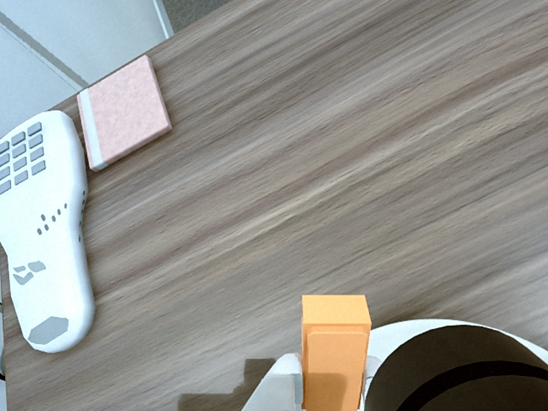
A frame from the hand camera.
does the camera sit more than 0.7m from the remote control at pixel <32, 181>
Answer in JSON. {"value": false}
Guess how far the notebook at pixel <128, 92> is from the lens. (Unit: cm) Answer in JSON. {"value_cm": 34.1}
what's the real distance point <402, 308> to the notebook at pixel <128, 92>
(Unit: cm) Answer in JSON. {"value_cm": 27.7}
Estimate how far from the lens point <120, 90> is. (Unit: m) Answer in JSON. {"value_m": 0.345}
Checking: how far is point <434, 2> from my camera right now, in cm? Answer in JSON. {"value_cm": 27.9}
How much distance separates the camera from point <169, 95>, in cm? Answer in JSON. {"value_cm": 33.5}
